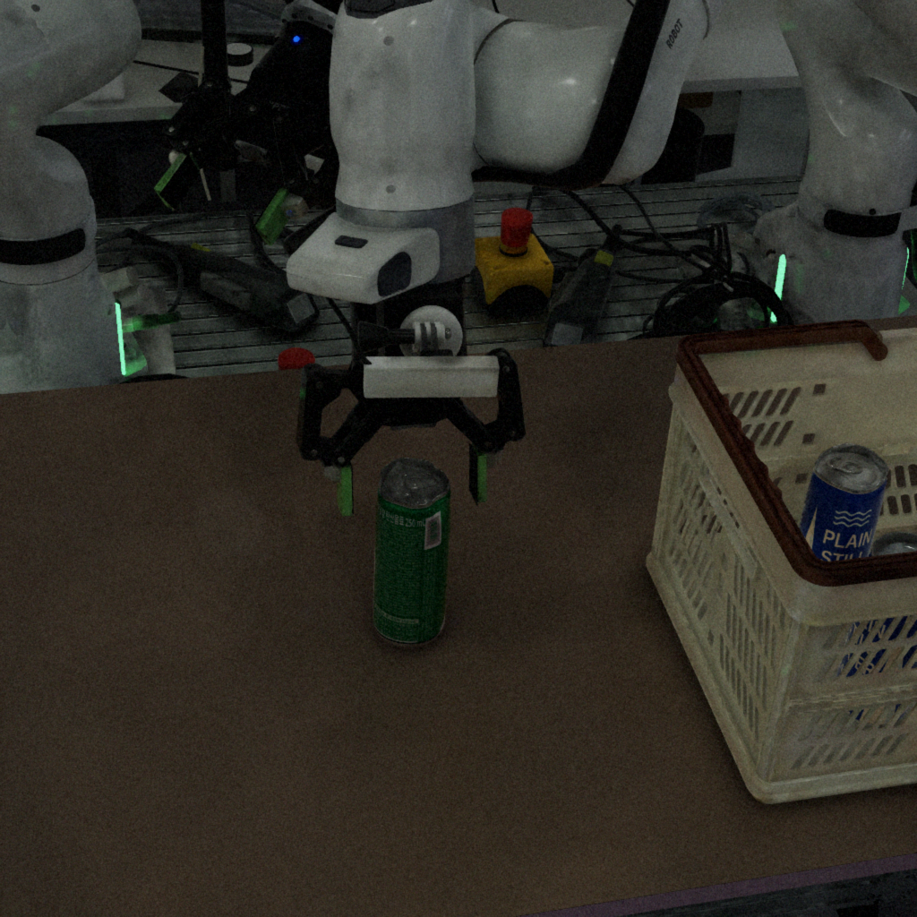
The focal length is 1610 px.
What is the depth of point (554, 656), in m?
1.160
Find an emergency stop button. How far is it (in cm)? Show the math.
Pixel: (510, 254)
Opposite edges: (473, 287), (542, 248)
Span in pixels = √((542 − 473)² + (287 − 248)²) = 79 px
Real span ≈ 8.7 cm
Distance = focal length × real span ÷ span in pixels = 1610 × 8.7 ÷ 79 = 177.3 cm
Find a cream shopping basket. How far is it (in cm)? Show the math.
Pixel: (784, 716)
Opposite edges: (781, 325), (781, 802)
Span in pixels = 802 − 325 = 477 px
Real span ≈ 32.6 cm
Distance = focal length × real span ÷ span in pixels = 1610 × 32.6 ÷ 477 = 110.0 cm
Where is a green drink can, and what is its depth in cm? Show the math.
Pixel: (424, 584)
Opposite edges: (409, 647), (414, 458)
Span in pixels = √((414 − 409)² + (647 − 458)²) = 189 px
Real span ≈ 13.9 cm
Distance = focal length × real span ÷ span in pixels = 1610 × 13.9 ÷ 189 = 118.4 cm
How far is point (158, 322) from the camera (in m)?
1.589
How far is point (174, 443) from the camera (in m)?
1.336
